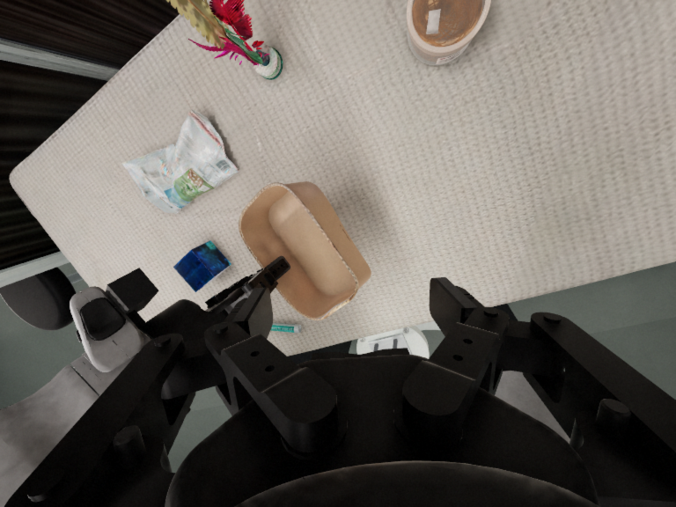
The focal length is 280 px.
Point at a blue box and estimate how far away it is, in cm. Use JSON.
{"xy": [200, 273], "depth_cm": 51.0}
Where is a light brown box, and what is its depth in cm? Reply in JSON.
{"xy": [326, 267], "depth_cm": 38.2}
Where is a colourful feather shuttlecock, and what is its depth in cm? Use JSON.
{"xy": [209, 20], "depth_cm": 30.1}
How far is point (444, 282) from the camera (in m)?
0.137
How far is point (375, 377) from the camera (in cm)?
7.7
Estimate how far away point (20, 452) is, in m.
0.171
